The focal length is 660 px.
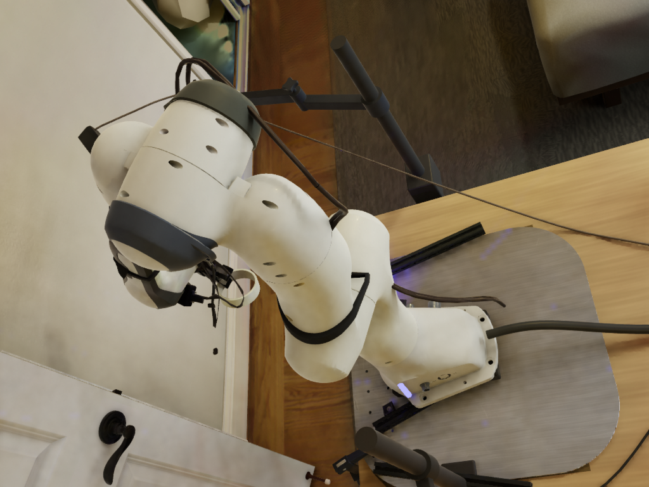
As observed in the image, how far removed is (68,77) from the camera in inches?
72.90

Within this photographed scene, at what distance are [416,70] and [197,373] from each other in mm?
1419

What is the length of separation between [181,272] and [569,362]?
66.8 cm

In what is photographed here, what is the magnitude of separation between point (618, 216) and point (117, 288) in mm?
1278

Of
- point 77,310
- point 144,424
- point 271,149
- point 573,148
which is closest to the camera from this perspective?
point 144,424

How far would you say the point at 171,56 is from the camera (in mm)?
2404

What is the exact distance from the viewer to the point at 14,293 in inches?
59.09

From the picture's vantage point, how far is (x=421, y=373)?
3.671 ft

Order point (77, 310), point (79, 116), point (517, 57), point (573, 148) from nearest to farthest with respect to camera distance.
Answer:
point (77, 310) → point (79, 116) → point (573, 148) → point (517, 57)

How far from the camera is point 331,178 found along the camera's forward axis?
8.359 ft

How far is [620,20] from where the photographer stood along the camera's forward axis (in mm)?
1684

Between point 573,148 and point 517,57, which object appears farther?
point 517,57

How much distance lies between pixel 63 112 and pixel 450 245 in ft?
3.72

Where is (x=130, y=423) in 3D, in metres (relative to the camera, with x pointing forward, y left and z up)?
(1.369, 0.400, -0.371)

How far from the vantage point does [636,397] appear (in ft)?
3.50

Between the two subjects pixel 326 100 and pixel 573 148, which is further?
pixel 573 148

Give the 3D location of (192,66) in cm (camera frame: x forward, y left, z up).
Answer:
(250.9, 49.8, 66.8)

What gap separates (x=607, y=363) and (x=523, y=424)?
172mm

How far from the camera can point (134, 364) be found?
5.940 feet

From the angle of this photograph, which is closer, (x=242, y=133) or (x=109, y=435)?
(x=242, y=133)

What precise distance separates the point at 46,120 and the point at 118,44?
0.50 m

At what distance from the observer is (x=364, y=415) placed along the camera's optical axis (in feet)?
4.10

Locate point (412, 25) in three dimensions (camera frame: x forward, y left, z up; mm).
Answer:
(2703, -358, 890)
